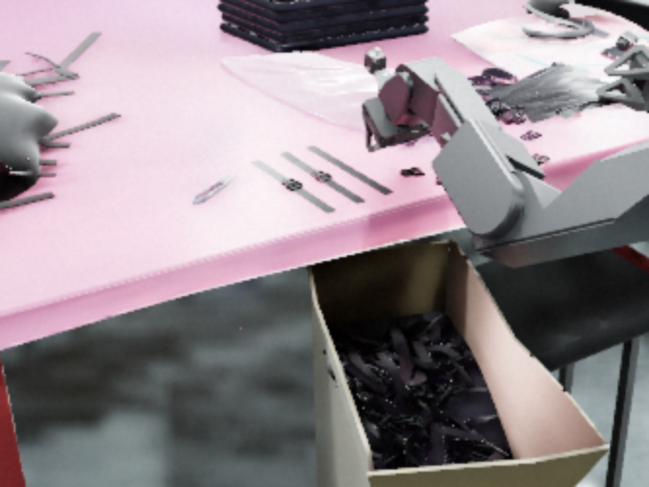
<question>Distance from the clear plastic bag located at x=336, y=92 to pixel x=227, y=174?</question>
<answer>1.0 ft.</answer>
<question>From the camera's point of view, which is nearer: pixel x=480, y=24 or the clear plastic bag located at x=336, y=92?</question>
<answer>The clear plastic bag located at x=336, y=92.</answer>
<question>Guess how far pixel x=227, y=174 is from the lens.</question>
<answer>4.9 ft.</answer>
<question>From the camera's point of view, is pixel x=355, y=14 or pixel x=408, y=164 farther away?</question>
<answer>Pixel x=355, y=14.</answer>
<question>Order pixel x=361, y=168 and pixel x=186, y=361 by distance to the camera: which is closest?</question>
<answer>Pixel x=361, y=168.</answer>
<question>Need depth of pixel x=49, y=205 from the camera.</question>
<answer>4.7 ft.</answer>
